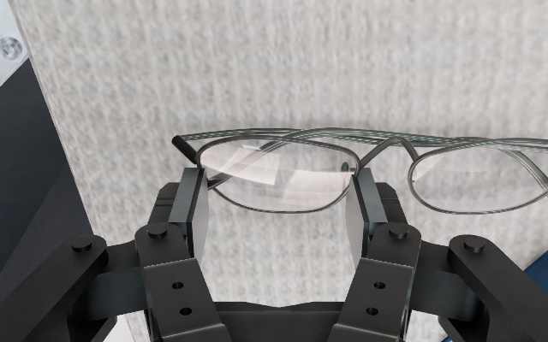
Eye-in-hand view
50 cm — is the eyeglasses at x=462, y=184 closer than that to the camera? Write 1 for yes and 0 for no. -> 1
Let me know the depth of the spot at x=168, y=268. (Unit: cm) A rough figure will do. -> 14 cm
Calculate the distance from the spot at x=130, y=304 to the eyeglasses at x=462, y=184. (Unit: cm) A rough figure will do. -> 11 cm
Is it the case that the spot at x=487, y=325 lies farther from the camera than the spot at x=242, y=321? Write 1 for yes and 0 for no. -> 1
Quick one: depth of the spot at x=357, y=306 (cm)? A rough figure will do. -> 13 cm
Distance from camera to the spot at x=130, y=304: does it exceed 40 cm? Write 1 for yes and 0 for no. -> 0
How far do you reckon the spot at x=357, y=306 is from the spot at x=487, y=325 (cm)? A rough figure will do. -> 5 cm
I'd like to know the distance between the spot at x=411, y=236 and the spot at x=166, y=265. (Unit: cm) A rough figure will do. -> 6 cm
